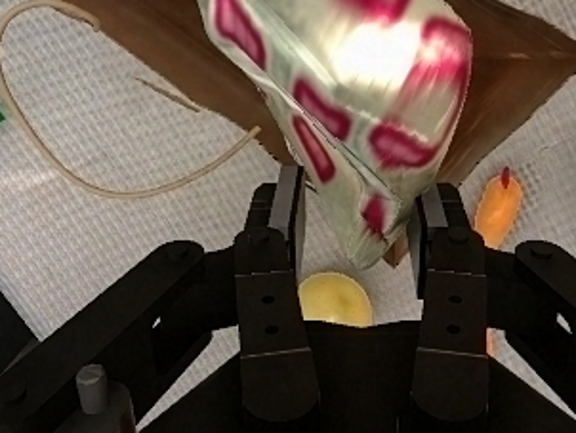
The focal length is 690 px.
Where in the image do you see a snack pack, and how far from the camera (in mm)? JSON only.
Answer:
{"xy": [292, 29], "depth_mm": 155}

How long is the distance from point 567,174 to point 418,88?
1.653 ft

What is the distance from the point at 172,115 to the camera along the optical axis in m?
0.620

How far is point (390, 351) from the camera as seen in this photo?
13.0 centimetres

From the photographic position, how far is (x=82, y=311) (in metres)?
0.144

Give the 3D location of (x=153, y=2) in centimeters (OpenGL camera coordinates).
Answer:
(-9.3, 14.8, -47.4)

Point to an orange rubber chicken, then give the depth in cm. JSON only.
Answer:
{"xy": [506, 205], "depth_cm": 58.3}

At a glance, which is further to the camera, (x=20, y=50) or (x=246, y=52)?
(x=20, y=50)

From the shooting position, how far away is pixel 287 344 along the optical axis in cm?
12.4

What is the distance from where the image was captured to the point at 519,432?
11.2cm

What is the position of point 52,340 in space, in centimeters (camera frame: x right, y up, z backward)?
(-4.4, -2.3, -13.7)

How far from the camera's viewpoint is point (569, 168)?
60.2 cm

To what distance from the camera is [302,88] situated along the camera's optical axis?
0.533 feet

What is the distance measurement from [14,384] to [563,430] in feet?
0.303

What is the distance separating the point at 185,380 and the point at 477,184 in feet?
1.142

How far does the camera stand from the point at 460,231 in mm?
160
